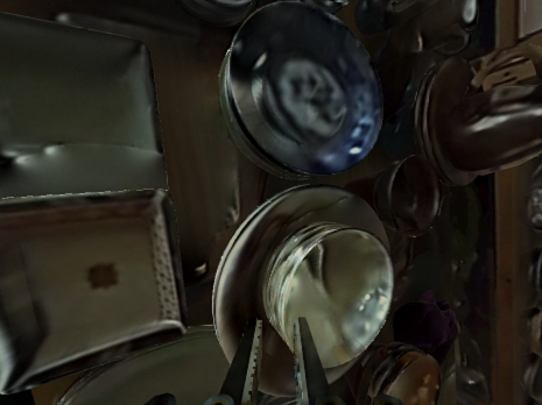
What's the distance between the brown pitcher at pixel (500, 139) and the dark round dishes at pixel (290, 77) (millimetres)? Digits only.
247
Please verify whether the lens is less than 100 mm from the brown pitcher at pixel (500, 139).
no
camera distance: the bowl at pixel (322, 272) less than the square plate at pixel (91, 297)?
no
